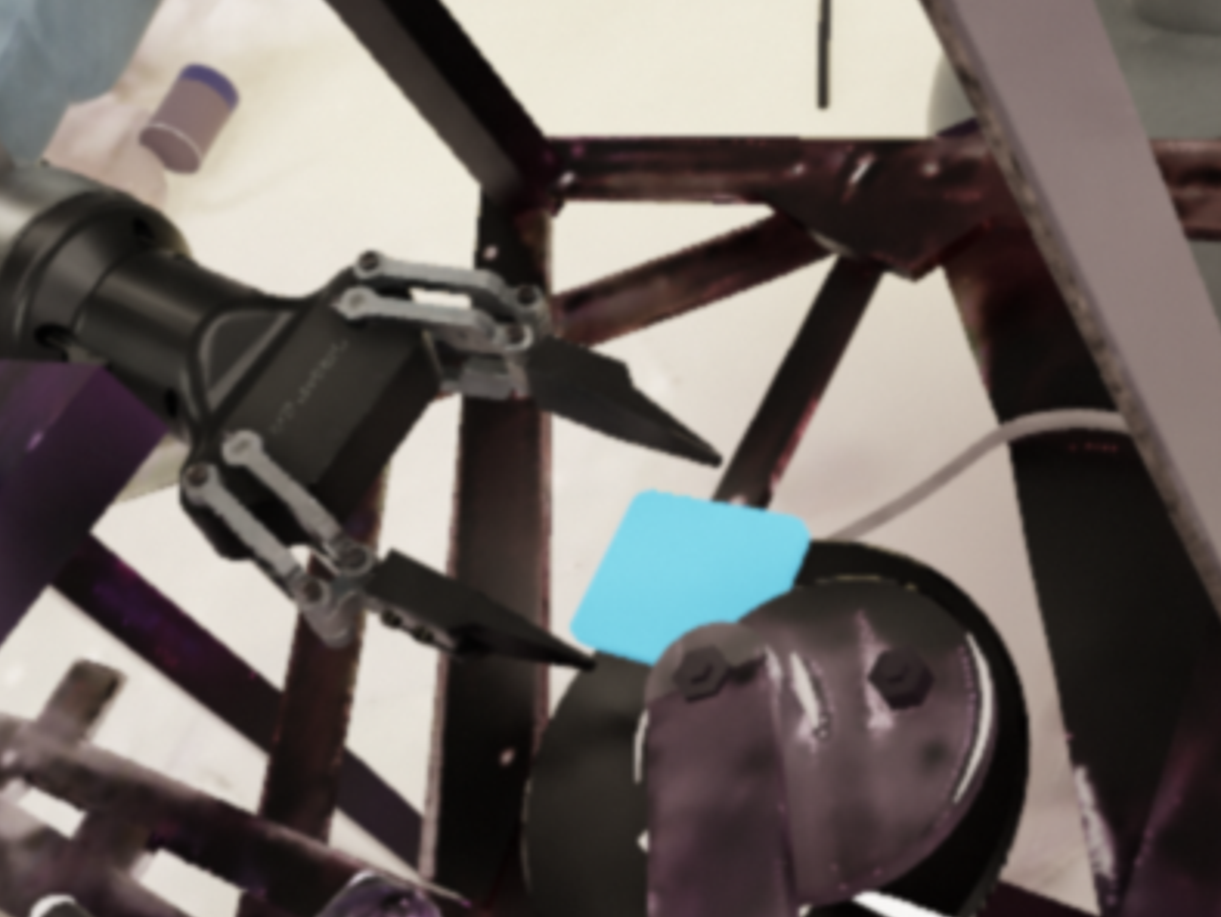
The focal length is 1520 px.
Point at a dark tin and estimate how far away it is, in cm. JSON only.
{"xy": [178, 137], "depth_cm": 197.8}
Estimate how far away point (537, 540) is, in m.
0.505
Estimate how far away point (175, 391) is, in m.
0.414
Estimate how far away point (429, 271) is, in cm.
42.0
